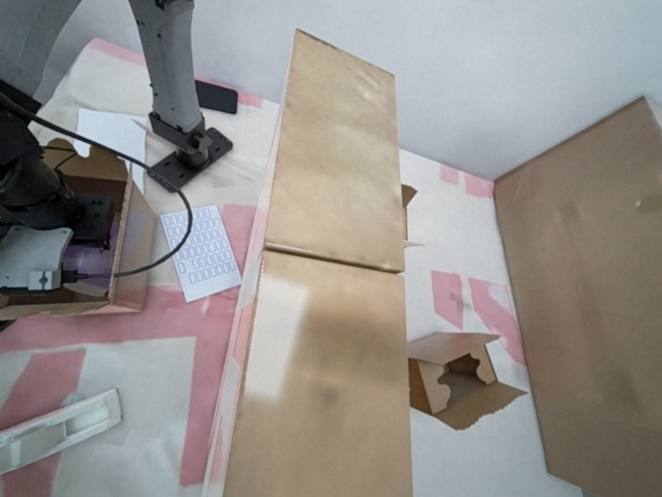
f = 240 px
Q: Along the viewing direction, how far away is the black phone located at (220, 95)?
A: Estimated at 65.4 cm.
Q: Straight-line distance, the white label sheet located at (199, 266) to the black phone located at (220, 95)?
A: About 46.9 cm, straight-line.
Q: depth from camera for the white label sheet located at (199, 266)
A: Roughly 52.1 cm.
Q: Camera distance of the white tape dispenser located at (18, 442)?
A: Roughly 30.5 cm from the viewpoint.
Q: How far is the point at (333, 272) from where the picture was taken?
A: Depth: 16.6 cm.
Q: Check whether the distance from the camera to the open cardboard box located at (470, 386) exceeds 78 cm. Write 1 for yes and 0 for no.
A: 0
